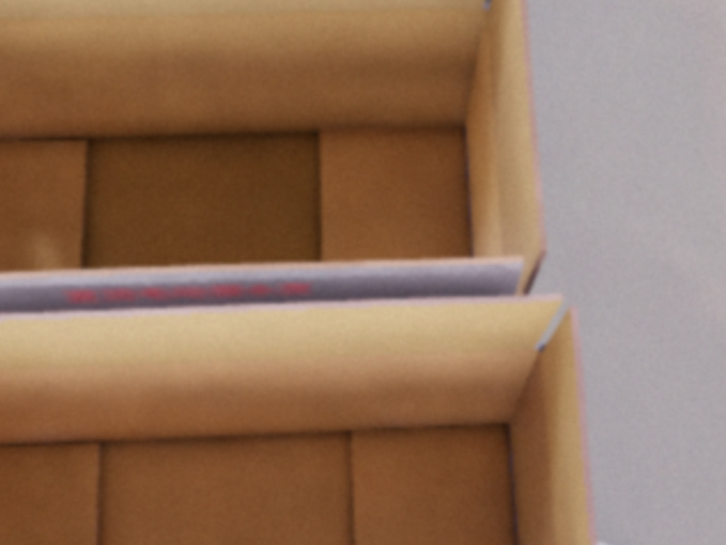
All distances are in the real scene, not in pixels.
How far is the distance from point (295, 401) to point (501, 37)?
264 mm

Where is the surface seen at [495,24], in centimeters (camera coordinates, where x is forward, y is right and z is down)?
(87.7, 8.2, -15.4)

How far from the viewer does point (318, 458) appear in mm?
978

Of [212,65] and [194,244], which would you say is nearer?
[212,65]

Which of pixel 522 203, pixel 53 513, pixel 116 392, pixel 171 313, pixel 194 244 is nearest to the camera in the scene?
pixel 171 313

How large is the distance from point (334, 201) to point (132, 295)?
0.319 m

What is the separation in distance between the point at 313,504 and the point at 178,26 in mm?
332

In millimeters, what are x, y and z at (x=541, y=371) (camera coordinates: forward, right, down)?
(826, 104, 58)

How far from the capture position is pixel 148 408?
91.0cm

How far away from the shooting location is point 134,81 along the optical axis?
986 mm

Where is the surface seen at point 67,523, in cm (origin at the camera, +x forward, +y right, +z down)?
(95.5, -19.7, 16.8)

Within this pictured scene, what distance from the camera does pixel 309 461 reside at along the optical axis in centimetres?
97.7

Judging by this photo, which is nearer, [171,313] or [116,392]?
[171,313]

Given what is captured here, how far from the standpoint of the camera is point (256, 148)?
3.482ft

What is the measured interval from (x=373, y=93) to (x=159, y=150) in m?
0.169

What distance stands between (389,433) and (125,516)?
7.38 inches

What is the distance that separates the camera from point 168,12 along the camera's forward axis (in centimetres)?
90.2

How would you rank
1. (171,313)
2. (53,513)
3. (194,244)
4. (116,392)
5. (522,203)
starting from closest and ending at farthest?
(171,313), (522,203), (116,392), (53,513), (194,244)

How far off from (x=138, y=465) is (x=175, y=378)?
0.480 ft

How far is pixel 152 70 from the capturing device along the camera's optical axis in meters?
0.972

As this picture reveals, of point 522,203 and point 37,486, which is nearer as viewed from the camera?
point 522,203

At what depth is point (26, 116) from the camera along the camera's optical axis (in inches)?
40.44

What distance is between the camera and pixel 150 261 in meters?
1.033
